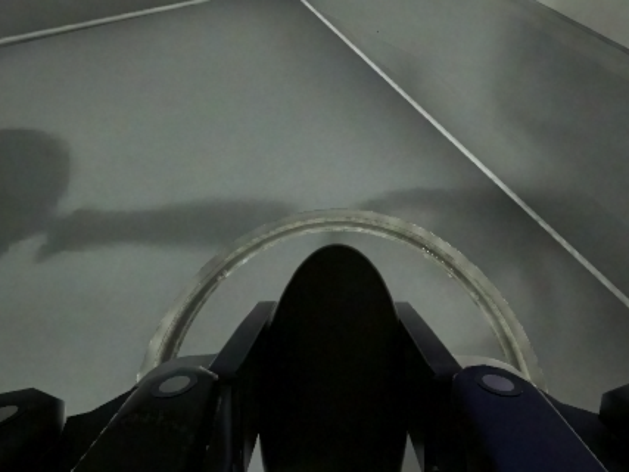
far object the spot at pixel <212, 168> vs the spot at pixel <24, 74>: the spot at pixel <24, 74>
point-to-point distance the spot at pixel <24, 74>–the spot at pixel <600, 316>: 573 mm
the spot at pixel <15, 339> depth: 185 mm
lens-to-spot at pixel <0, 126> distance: 283 mm
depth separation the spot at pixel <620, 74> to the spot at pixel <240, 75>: 177 mm
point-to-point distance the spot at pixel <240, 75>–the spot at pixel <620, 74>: 311 mm
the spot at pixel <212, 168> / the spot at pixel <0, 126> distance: 217 mm
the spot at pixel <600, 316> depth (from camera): 169 mm
